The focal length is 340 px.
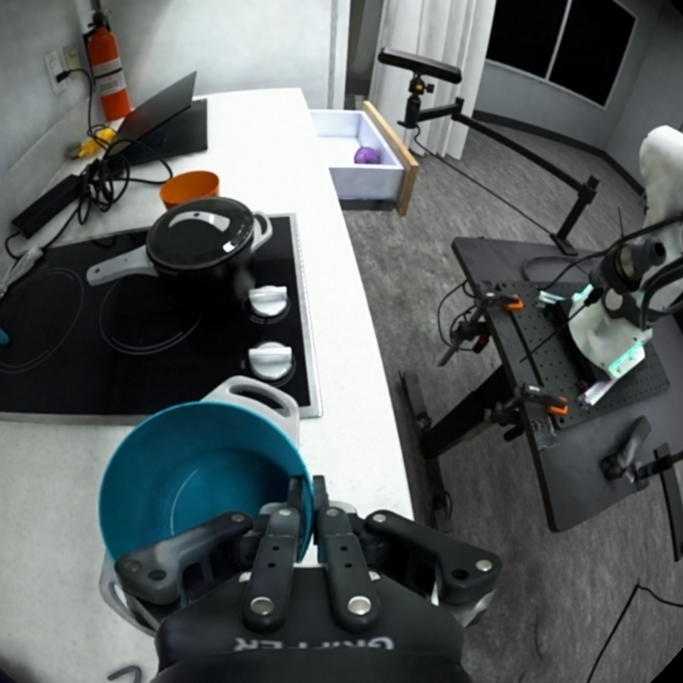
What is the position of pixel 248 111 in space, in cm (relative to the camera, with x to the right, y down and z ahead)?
(-22.1, -57.7, 68.9)

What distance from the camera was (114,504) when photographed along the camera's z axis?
0.141 meters

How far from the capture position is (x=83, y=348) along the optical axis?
1.001ft

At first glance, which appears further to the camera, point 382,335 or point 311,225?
point 382,335

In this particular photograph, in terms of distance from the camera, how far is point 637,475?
0.421 m

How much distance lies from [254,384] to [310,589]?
11.8 centimetres

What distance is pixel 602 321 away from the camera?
450 millimetres

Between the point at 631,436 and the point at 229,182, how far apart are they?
0.831 m

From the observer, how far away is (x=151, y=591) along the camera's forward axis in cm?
6.9

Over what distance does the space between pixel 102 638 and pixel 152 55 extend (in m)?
1.284

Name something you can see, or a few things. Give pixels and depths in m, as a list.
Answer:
- laptop (156,130): 0.588 m
- fire extinguisher (99,53): 0.488 m

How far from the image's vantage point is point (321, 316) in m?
0.371

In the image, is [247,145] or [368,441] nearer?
[368,441]

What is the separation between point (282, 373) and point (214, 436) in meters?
0.119

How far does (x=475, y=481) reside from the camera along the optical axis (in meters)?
1.140

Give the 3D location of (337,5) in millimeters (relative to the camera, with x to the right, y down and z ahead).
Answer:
(23, -993, 651)

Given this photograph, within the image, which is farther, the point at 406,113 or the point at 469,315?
the point at 469,315

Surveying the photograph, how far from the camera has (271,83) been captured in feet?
2.772
